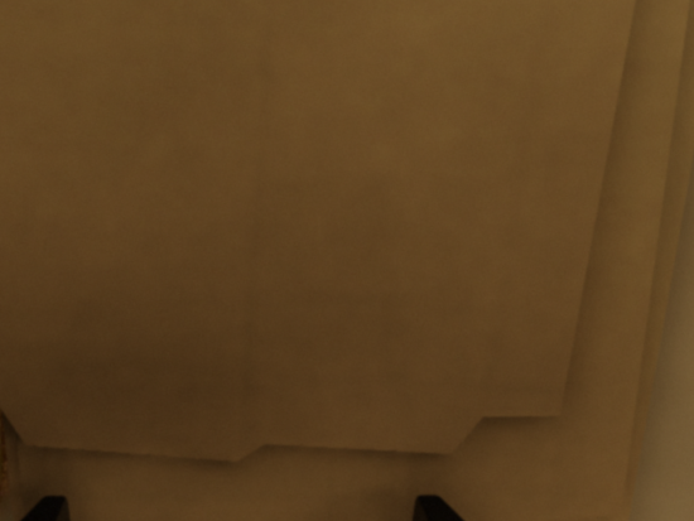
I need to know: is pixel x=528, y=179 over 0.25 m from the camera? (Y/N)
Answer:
N
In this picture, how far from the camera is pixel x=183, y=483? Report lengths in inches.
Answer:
5.2 in
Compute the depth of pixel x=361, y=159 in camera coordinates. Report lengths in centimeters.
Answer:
11.6 cm
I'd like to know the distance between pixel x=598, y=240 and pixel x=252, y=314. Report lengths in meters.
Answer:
0.064 m
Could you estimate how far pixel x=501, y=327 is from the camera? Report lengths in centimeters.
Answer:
12.7 cm
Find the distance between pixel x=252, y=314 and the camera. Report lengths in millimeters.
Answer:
120 mm
